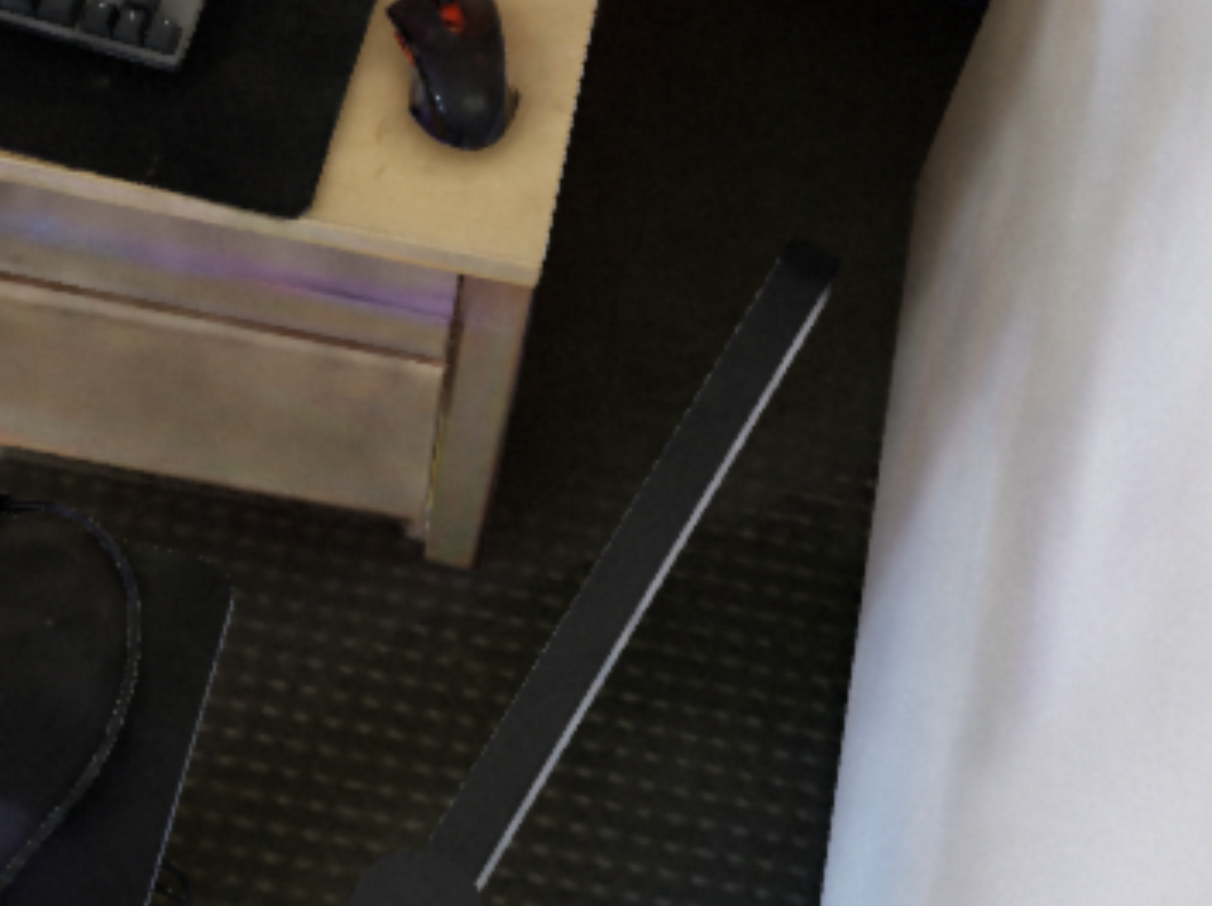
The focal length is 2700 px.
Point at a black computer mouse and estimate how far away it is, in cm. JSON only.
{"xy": [465, 29], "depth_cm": 163.7}
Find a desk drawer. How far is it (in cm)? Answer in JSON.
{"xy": [238, 430], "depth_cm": 220.4}
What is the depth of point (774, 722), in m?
2.340
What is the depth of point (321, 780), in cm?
227.1
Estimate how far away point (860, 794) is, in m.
2.166
